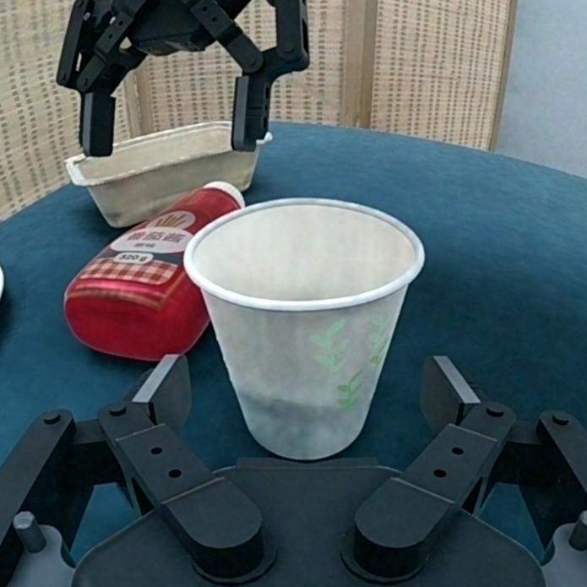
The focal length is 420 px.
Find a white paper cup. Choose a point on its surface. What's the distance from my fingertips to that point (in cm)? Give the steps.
Where the fingertips would meet: pixel (306, 373), depth ≈ 15.5 cm
White paper cup: pixel (325, 351), depth ≈ 11.9 cm
Forward = object depth − fingertip depth = 11.9 − 15.5 = -3.6 cm
Right of the fingertips ≈ 0.7 cm
Down from the fingertips ≈ -0.9 cm
Distance = √(forward² + right² + down²) = √((-3.6)² + 0.7² + (-0.9)²) = 3.8 cm
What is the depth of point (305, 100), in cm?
73.6
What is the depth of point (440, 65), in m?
0.76
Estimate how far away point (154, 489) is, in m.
0.07
